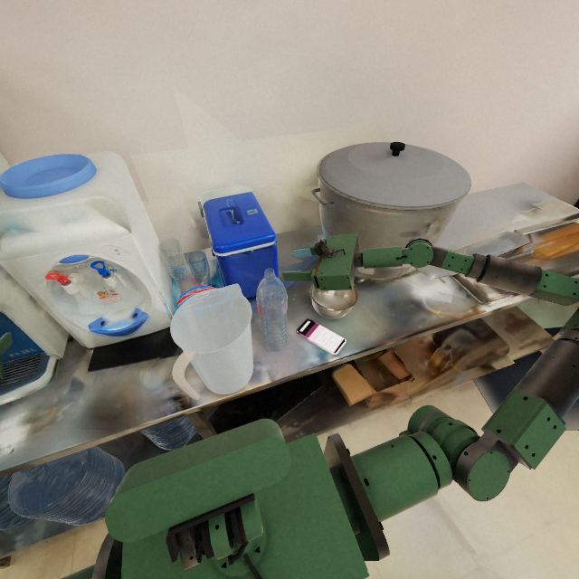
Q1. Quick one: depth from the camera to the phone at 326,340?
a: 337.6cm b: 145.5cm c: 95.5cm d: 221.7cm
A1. c

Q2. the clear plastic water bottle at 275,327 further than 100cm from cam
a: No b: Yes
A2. a

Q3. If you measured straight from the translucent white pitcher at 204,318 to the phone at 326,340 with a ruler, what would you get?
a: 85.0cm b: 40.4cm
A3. b

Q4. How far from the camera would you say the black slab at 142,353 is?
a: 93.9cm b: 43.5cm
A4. a

